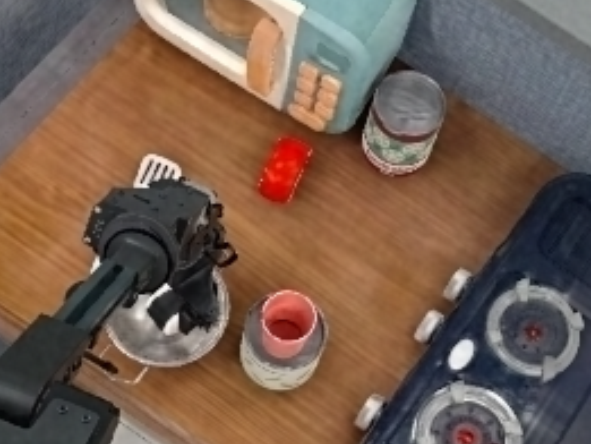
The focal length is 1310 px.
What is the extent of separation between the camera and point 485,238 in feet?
3.71

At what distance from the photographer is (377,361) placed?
3.531ft

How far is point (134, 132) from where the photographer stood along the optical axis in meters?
1.14

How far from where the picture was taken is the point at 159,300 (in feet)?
3.41

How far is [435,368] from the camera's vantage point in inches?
40.51

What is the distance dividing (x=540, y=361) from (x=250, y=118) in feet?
1.09

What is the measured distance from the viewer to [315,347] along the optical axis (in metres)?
1.03

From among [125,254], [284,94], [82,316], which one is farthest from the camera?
[284,94]

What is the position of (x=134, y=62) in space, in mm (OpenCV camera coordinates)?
(-141, -140, 1168)

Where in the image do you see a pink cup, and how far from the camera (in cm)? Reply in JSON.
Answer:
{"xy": [293, 320], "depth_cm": 103.1}

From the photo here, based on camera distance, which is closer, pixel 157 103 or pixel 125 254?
pixel 125 254

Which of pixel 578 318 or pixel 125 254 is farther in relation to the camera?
pixel 578 318

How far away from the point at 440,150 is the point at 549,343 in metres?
0.21

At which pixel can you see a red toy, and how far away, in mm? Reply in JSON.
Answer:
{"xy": [275, 175], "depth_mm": 1105}

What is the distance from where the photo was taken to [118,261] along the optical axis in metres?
0.78

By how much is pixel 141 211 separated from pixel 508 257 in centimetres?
38.2

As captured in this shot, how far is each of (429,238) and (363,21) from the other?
0.20m

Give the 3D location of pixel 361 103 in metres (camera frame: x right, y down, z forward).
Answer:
(0.055, -0.100, 1.101)

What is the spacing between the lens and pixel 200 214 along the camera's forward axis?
87.0 centimetres
